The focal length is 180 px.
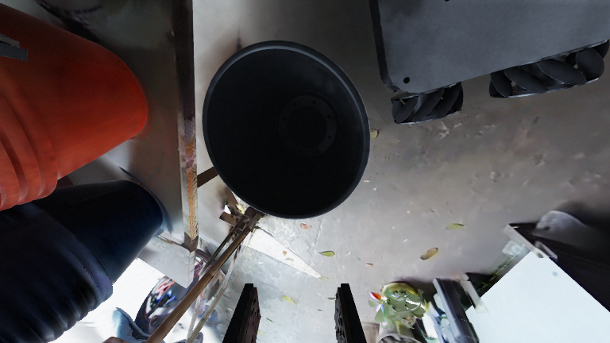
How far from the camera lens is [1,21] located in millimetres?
211

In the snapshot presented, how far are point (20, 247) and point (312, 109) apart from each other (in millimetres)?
552

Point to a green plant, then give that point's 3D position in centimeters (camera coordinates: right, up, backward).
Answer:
[407, 300], at (57.6, -72.3, -102.4)

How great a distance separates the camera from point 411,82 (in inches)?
15.51

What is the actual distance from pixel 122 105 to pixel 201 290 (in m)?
0.641

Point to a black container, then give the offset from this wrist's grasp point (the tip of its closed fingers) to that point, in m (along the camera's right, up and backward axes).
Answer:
[262, 102], offset (-0.092, 0.226, -0.315)

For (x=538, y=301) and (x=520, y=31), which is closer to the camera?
(x=520, y=31)

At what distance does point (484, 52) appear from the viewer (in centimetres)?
34.7

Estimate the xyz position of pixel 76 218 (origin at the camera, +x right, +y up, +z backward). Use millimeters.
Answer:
(-435, -90, -348)

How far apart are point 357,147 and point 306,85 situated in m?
0.193

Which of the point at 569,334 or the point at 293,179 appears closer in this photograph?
the point at 293,179

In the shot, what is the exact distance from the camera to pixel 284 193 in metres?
0.410

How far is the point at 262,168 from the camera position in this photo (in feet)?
1.439

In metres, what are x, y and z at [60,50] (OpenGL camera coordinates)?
(-0.337, 0.167, -0.252)

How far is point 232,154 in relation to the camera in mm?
391

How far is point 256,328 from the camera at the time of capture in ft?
0.306

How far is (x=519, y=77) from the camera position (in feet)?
1.466

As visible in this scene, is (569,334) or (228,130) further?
(569,334)

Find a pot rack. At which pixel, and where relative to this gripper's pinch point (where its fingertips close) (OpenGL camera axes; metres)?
[207,278], offset (-0.365, -0.335, -0.595)

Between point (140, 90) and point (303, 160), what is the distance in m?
0.376
